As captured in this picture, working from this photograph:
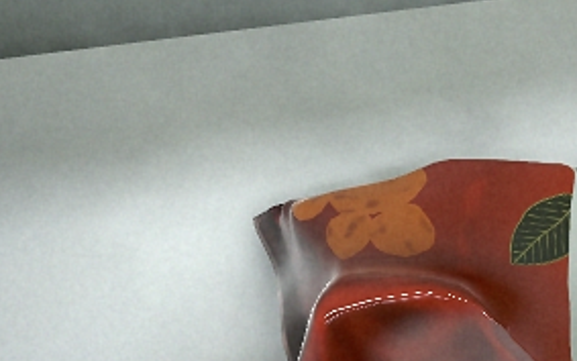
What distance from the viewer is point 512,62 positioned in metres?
0.310

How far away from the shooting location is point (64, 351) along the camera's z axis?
252 millimetres

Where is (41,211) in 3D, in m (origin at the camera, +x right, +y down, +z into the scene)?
(-0.089, 0.012, 0.287)

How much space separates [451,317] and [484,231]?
0.163ft

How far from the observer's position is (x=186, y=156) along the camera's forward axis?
0.296 m

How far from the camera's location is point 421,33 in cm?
32.4

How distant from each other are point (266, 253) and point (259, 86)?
0.263 feet

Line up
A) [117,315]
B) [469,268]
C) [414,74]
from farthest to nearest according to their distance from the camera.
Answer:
[414,74] > [117,315] > [469,268]

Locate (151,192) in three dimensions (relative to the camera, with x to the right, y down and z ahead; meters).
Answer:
(-0.050, 0.005, 0.287)

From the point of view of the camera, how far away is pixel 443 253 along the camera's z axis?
19.7 centimetres

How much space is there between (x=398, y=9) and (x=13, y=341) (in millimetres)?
204

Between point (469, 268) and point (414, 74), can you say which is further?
point (414, 74)

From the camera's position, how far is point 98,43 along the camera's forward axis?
1.099 ft

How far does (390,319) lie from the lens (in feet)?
0.512

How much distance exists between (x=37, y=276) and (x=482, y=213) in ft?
0.512

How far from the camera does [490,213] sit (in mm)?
203

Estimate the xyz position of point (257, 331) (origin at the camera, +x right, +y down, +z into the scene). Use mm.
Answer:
(-10, 50, 249)

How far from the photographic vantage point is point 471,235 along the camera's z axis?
200mm

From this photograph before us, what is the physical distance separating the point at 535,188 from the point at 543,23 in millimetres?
145

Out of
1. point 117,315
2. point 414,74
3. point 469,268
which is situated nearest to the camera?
point 469,268

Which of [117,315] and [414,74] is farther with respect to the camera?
[414,74]

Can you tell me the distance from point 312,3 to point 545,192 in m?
0.160
